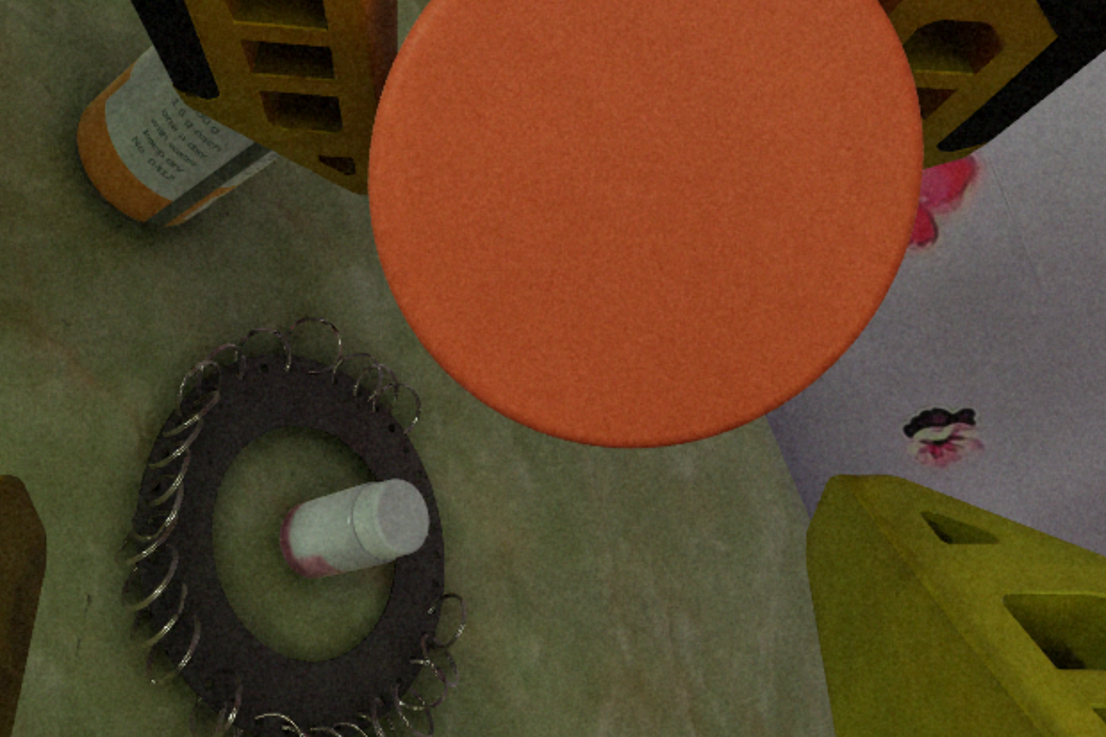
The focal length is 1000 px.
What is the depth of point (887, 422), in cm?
65.2
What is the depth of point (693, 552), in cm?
56.1
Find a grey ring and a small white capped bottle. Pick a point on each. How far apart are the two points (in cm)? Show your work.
Grey ring: at (241, 422), depth ≈ 35.3 cm
Small white capped bottle: at (329, 520), depth ≈ 33.9 cm
Offset across the image ≈ 4.6 cm
Depth offset = 35.3 − 33.9 = 1.4 cm
Distance = √(offset across the image² + depth offset²) = √(4.6² + 1.4²) = 4.8 cm
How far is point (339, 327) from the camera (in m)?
0.410
